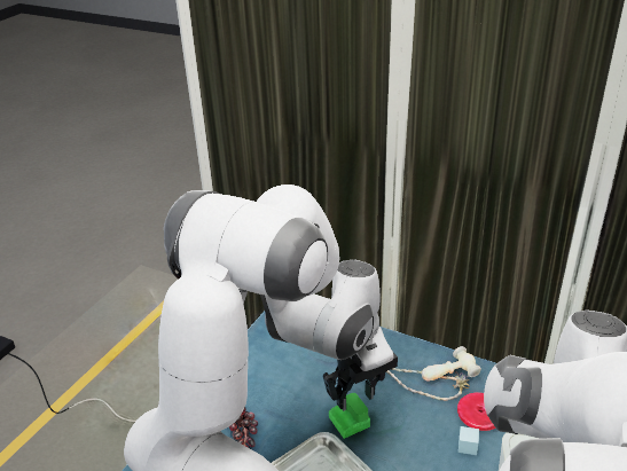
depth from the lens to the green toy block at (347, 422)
Around 143 cm
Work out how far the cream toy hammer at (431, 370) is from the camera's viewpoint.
Around 154 cm
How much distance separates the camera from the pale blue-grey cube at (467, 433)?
Around 138 cm
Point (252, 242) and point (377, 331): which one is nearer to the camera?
Point (252, 242)
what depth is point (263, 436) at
Around 145 cm
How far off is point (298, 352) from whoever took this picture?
Around 165 cm
